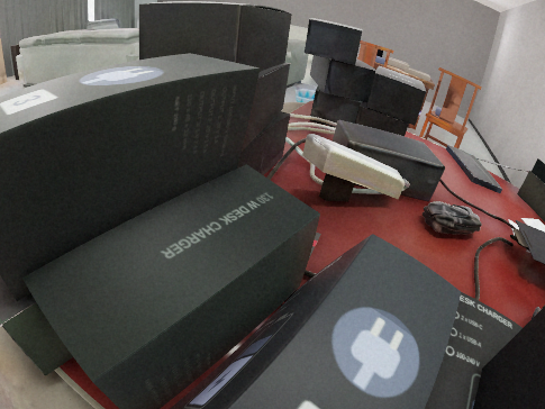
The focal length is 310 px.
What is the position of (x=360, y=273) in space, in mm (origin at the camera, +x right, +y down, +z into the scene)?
(50, 38, 168)

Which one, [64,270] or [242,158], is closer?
[64,270]

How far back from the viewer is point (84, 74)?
0.492 feet

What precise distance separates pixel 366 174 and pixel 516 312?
10.46 inches

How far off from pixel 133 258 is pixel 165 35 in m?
0.21

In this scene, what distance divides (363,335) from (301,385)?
1.63 inches

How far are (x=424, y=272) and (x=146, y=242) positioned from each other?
169 millimetres

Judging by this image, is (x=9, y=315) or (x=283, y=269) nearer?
(x=9, y=315)

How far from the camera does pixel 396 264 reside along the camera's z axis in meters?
0.18

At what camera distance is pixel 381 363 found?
0.12 metres

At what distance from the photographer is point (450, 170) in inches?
24.05

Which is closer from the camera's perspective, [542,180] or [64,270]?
[64,270]

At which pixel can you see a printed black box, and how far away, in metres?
[124, 150], 0.140 metres

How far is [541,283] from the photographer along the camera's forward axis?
1.165 ft

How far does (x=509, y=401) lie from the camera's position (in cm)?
10.3

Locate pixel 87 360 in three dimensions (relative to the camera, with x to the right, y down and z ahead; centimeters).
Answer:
(-7.7, 6.5, 10.2)

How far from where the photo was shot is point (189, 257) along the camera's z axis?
0.531ft

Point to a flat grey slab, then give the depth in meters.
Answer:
(473, 167), 0.630 meters

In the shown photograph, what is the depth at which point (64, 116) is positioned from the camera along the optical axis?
0.339 feet
